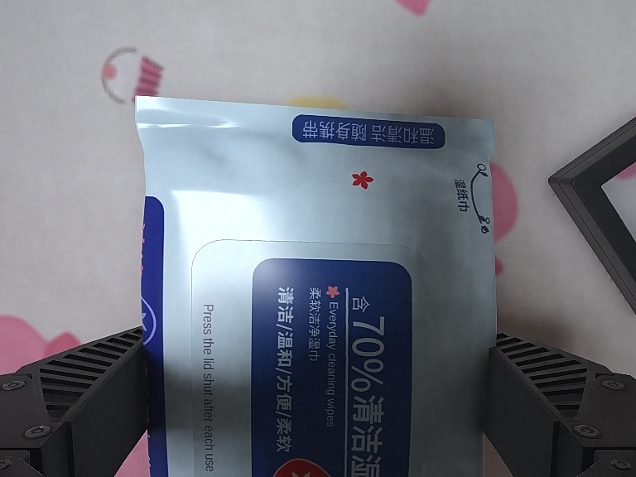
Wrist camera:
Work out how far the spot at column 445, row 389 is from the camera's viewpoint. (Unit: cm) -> 14.6
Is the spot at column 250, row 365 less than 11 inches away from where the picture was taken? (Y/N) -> Y
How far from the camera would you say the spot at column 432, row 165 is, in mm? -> 148
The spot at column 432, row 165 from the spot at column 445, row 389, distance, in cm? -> 6.4
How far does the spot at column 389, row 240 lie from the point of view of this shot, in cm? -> 14.3
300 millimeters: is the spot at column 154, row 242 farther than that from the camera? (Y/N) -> N
